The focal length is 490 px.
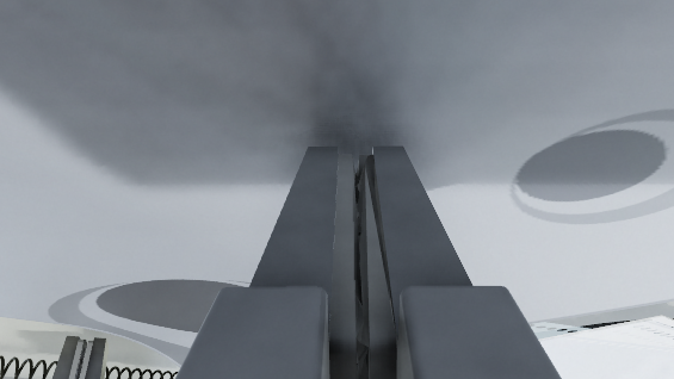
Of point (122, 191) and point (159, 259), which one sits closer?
point (122, 191)

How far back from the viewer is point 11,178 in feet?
0.270

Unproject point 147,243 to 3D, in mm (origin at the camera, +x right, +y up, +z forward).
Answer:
(-42, -12, 108)

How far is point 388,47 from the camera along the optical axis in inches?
2.24

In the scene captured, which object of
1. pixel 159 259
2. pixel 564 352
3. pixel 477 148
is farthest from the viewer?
pixel 564 352

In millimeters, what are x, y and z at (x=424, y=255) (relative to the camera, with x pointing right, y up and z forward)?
(8, -6, 44)

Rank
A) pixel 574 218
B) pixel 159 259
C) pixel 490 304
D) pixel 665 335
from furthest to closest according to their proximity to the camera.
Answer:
pixel 665 335 → pixel 159 259 → pixel 574 218 → pixel 490 304

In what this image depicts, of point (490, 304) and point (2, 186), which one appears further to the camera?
point (2, 186)

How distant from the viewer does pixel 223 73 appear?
0.200ft

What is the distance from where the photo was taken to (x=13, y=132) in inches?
2.81

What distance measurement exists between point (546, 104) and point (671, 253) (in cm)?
6.7

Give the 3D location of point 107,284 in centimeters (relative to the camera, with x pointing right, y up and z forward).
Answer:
(-6.2, -2.6, 13.3)

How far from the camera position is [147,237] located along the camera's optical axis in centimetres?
10.5

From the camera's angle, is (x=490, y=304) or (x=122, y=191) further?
(x=122, y=191)

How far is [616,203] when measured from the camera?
9.0cm

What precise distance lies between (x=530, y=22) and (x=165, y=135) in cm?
5.1

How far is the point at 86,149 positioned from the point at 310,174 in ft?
0.124

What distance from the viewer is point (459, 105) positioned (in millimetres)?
66

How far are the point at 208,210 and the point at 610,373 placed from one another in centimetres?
25.3

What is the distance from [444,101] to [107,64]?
0.042 m

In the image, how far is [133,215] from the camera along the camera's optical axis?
0.095m

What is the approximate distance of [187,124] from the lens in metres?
0.070

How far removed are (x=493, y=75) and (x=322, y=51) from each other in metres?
0.022
